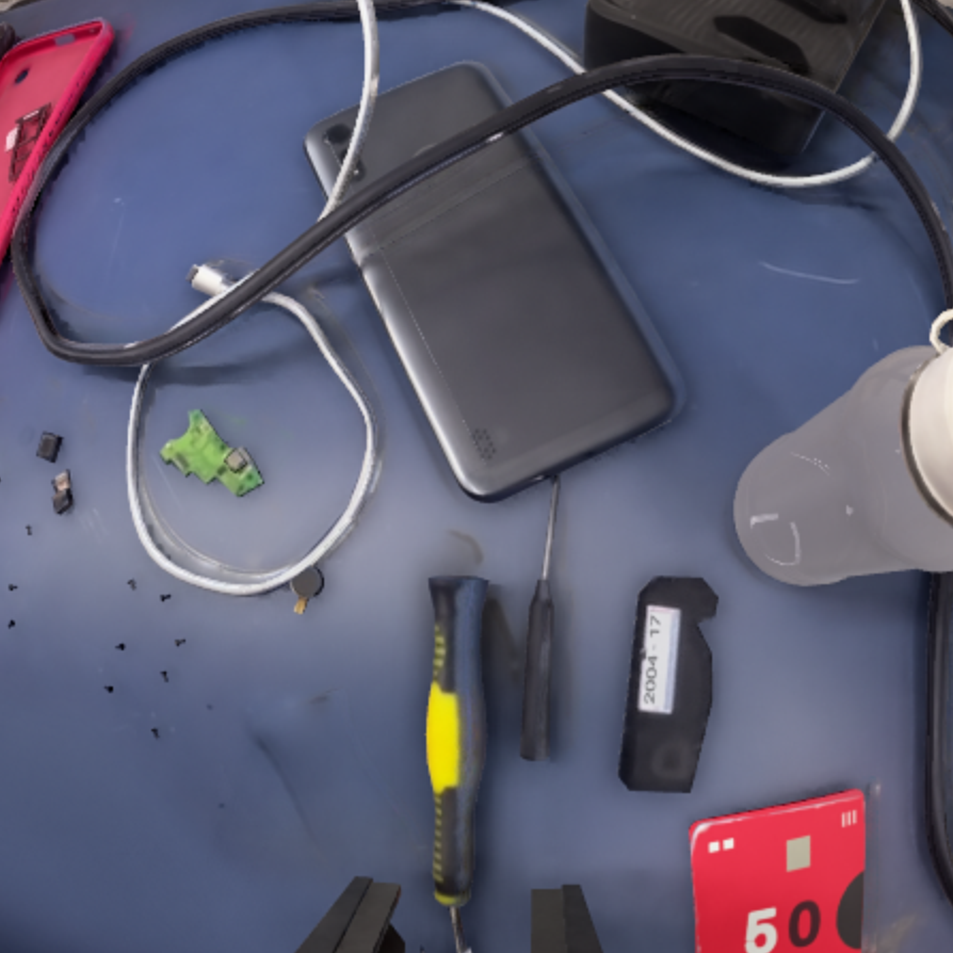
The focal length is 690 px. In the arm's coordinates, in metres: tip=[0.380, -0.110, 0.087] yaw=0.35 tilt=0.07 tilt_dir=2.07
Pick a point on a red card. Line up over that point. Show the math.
Red card: at (781, 913)
Spot straight below the gripper: (478, 875)
Offset right in the image ~ 0.093 m
Offset up in the image ~ -0.016 m
Image right, in the arm's axes = (cos(yaw), sin(yaw)) = (cos(0.35), sin(0.35)) = (0.939, 0.343)
Image up, in the arm's axes = (-sin(yaw), cos(yaw)) = (-0.343, 0.939)
Move = offset right * image right + offset up * image up = 0.093 * (0.939, 0.343) + (-0.016) * (-0.343, 0.939) = (0.093, 0.017) m
New position = tip + move = (0.380, -0.110) + (0.093, 0.017) = (0.473, -0.093) m
Distance to move = sqrt(0.093**2 + 0.017**2) = 0.095 m
Already lined up (within 0.02 m)? 0.095 >= 0.02, so no
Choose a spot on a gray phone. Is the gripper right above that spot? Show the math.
Gray phone: at (504, 352)
Spot straight below the gripper: (478, 875)
Offset right in the image ~ 0.006 m
Offset up in the image ~ 0.157 m
Image right, in the arm's axes = (cos(yaw), sin(yaw)) = (cos(0.35), sin(0.35)) = (0.939, 0.343)
Image up, in the arm's axes = (-sin(yaw), cos(yaw)) = (-0.343, 0.939)
Move = offset right * image right + offset up * image up = 0.006 * (0.939, 0.343) + 0.157 * (-0.343, 0.939) = (-0.048, 0.149) m
New position = tip + move = (0.380, -0.110) + (-0.048, 0.149) = (0.332, 0.039) m
Distance to move = sqrt((-0.048)**2 + 0.149**2) = 0.157 m
Lined up (within 0.02 m)? 0.157 >= 0.02, so no
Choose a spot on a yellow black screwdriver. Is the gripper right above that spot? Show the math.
Yellow black screwdriver: at (444, 728)
Spot straight below the gripper: (478, 875)
Offset right in the image ~ -0.007 m
Offset up in the image ~ 0.050 m
Image right, in the arm's axes = (cos(yaw), sin(yaw)) = (cos(0.35), sin(0.35)) = (0.939, 0.343)
Image up, in the arm's axes = (-sin(yaw), cos(yaw)) = (-0.343, 0.939)
Move = offset right * image right + offset up * image up = -0.007 * (0.939, 0.343) + 0.050 * (-0.343, 0.939) = (-0.024, 0.045) m
New position = tip + move = (0.380, -0.110) + (-0.024, 0.045) = (0.356, -0.065) m
Distance to move = sqrt((-0.024)**2 + 0.045**2) = 0.051 m
Lined up (within 0.02 m)? 0.051 >= 0.02, so no
